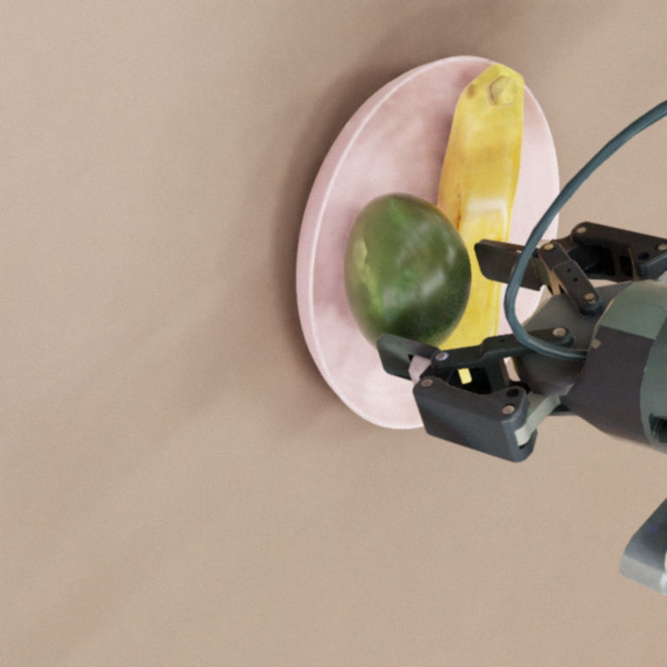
Tell me the distance from the camera to the dark green avocado seen at x=396, y=234. I need it in centimeters. Reply in plain English. Answer: Looking through the camera, the dark green avocado seen at x=396, y=234 is about 89.6 centimetres away.
Work out how far point x=551, y=465 is from the camera's viewpoint. I need it in centimeters. Reply in plain English. Answer: From where the picture was taken, point x=551, y=465 is about 113.6 centimetres away.
Need depth of point x=299, y=83 from the camera. I need it in centimeters. Reply in plain English. Answer: The z-distance from the camera to point x=299, y=83 is 89.2 centimetres.
What's the range from the camera to point x=543, y=97? I need it in centimeters. Reply in plain English. Answer: The distance between the lens and point x=543, y=97 is 103.8 centimetres.
Estimate the real-world distance between the dark green avocado seen at x=396, y=234 and point x=227, y=549. I need it in centimeters. Reply in plain English. Answer: Taking depth into account, the dark green avocado seen at x=396, y=234 and point x=227, y=549 are 18.4 centimetres apart.
What is the true 3D distance from point x=543, y=97 to point x=128, y=207? I need it in centimeters. Reply in plain English. Answer: The 3D distance between point x=543, y=97 and point x=128, y=207 comes to 30.5 centimetres.
